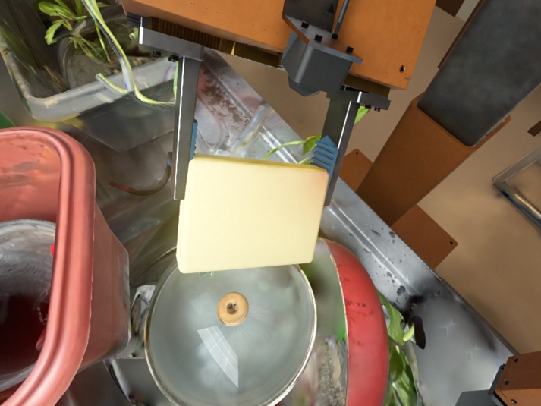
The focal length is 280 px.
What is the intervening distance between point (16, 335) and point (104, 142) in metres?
0.260

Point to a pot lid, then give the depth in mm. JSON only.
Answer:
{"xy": [212, 328], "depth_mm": 354}

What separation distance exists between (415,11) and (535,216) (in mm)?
1733

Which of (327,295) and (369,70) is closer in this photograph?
(369,70)

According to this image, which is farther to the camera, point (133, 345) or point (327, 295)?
point (327, 295)

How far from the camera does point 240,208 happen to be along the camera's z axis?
0.168m

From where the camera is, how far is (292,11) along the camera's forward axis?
0.420 ft

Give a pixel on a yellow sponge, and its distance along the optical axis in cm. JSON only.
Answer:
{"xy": [273, 219], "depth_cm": 17.9}

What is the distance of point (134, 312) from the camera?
44.3 cm

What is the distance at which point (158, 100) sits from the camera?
41.4 centimetres

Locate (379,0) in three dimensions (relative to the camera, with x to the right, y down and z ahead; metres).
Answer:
(0.058, -0.107, 0.142)

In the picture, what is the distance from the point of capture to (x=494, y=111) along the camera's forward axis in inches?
15.46

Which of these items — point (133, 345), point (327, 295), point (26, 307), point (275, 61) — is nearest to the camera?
point (275, 61)

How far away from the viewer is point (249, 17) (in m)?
0.125

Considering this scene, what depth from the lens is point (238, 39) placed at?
0.442 feet

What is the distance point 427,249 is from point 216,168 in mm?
1102

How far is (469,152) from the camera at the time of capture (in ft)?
1.492

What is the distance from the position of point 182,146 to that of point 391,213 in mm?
678

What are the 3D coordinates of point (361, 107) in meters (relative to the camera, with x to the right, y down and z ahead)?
(0.119, -0.124, 0.354)
